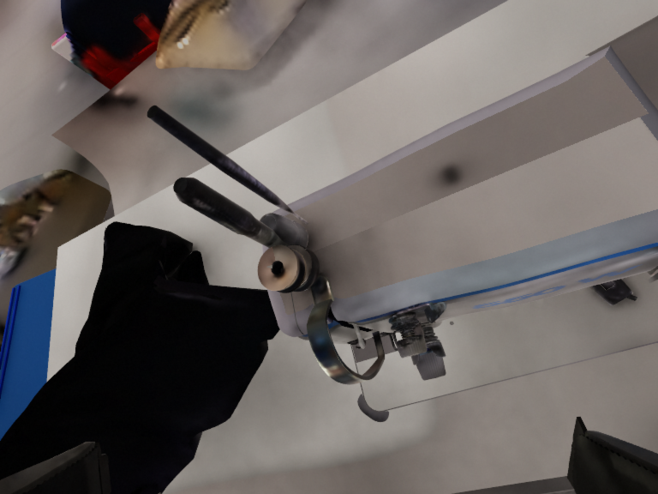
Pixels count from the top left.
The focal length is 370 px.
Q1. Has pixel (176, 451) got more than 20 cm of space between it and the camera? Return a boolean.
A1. true

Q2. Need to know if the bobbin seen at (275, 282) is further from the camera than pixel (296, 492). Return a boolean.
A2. false

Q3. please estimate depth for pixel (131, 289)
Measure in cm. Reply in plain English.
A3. Depth: 51.4 cm.

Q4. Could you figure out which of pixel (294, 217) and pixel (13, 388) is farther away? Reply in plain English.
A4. Pixel (13, 388) is the more distant one.

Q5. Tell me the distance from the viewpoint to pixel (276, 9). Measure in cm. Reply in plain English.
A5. Roughly 72.1 cm.

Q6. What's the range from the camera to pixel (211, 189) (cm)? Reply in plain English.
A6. About 13.9 cm from the camera.

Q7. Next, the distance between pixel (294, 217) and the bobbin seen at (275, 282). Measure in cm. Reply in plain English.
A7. Straight line: 5.8 cm.

